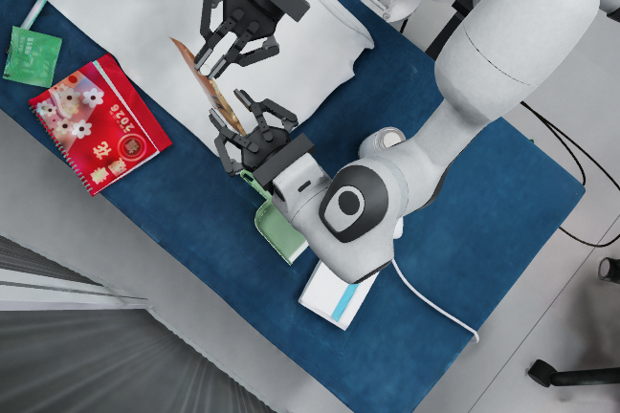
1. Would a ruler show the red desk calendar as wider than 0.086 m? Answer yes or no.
Yes.
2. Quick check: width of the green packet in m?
0.09
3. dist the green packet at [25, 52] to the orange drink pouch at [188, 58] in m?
0.42
